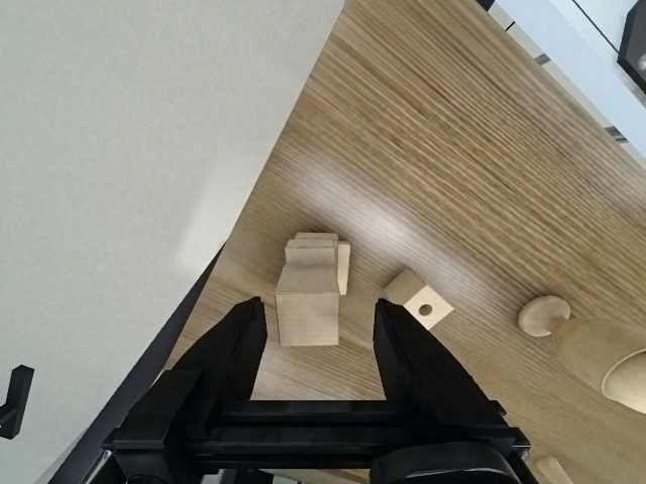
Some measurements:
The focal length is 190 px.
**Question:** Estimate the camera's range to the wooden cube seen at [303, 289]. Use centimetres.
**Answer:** 8.7 centimetres.

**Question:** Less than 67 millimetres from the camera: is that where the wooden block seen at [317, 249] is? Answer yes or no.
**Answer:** No.

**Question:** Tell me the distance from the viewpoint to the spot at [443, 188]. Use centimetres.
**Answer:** 14.0 centimetres.

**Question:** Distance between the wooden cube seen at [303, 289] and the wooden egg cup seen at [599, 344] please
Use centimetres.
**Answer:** 19.7 centimetres.

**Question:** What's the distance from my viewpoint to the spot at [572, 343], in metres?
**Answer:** 0.136 metres.

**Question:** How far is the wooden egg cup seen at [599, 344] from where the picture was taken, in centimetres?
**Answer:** 12.6 centimetres.

